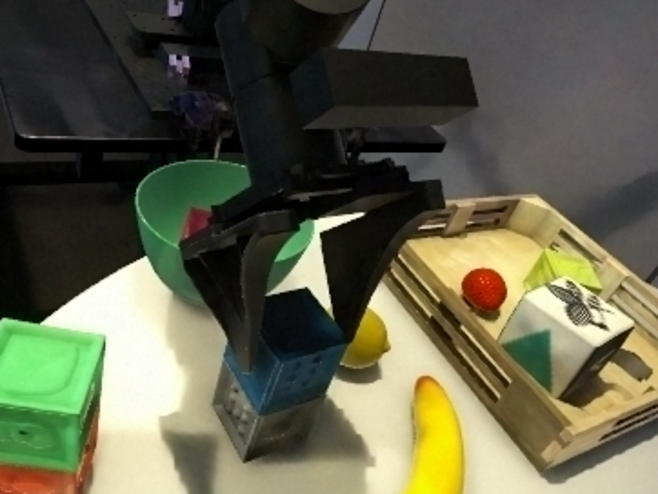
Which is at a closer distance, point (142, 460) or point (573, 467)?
point (142, 460)

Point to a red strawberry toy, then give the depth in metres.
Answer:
(478, 291), 0.593 metres

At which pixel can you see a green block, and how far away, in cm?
[59, 382], 28.1 cm

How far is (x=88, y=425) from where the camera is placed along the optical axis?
1.041ft

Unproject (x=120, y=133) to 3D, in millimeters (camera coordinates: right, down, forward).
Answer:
(-227, -123, 621)

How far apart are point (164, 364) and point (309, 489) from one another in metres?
0.15

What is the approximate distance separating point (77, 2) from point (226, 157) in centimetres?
132.7

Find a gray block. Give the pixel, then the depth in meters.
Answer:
(264,431), 0.385 meters

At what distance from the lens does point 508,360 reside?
1.583 feet

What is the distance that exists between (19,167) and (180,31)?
3.439ft

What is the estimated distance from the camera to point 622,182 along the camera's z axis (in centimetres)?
136.6

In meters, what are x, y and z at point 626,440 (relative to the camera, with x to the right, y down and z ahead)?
(0.270, 0.177, 0.528)

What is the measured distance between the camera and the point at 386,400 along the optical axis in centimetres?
47.9

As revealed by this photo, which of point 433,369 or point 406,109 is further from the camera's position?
point 433,369

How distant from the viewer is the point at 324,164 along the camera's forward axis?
300 millimetres

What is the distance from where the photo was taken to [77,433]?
27.8 centimetres

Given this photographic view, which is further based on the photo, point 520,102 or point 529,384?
point 520,102

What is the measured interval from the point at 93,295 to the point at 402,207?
0.29 metres

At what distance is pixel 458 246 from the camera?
2.311ft

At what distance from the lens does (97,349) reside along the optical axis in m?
0.30
